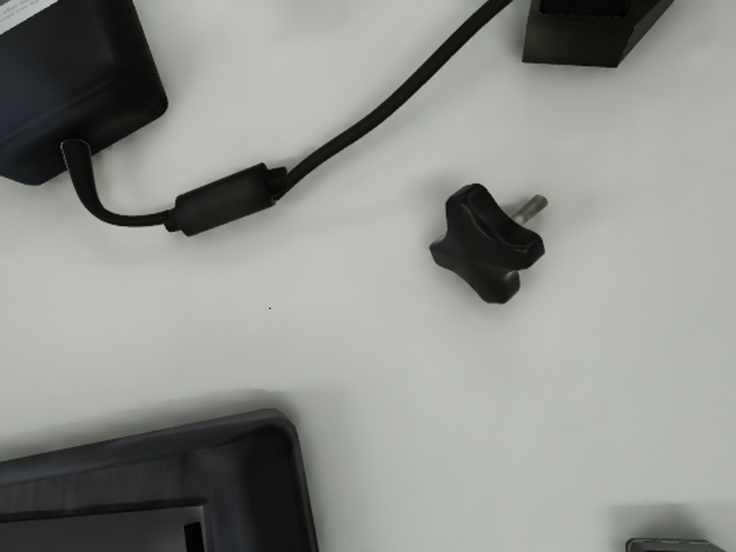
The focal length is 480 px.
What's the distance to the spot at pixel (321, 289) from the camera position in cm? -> 19.0 cm
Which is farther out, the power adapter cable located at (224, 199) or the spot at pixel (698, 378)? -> The power adapter cable located at (224, 199)
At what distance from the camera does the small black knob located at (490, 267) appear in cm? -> 15.3 cm
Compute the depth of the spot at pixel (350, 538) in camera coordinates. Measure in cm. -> 16.8 cm
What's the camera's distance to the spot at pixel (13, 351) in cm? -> 21.6 cm
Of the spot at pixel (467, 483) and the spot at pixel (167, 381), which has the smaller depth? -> The spot at pixel (467, 483)
